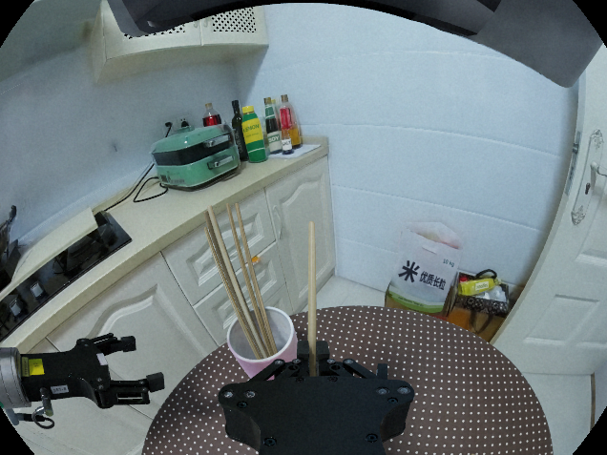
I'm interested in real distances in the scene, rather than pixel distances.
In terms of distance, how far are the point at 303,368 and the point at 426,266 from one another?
88.9cm

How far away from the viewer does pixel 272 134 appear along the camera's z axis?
1.030 metres

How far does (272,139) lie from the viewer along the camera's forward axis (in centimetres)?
104.4

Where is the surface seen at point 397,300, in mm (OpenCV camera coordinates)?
(435, 340, 1032)

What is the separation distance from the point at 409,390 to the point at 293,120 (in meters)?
1.107

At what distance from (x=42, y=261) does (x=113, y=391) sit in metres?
0.570

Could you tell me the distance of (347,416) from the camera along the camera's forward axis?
2.96 inches

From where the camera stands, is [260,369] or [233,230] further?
[233,230]

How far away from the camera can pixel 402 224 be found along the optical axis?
976 mm

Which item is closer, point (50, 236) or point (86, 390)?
point (86, 390)

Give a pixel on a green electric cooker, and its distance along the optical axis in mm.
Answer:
(213, 149), 783 mm

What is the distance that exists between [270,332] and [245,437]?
0.218 metres

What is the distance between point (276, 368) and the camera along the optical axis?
0.118 metres

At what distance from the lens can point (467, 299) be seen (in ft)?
2.664

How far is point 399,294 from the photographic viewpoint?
3.329 feet

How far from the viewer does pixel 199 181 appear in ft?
2.533

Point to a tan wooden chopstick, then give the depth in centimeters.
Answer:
[311,284], 16.5 centimeters

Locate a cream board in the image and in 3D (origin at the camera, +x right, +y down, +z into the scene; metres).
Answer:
(85, 224), at (-0.641, -0.008, 0.511)

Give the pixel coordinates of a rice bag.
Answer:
[420, 277]

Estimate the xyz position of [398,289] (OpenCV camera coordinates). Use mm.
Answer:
(428, 280, 1015)

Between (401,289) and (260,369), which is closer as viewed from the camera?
(260,369)
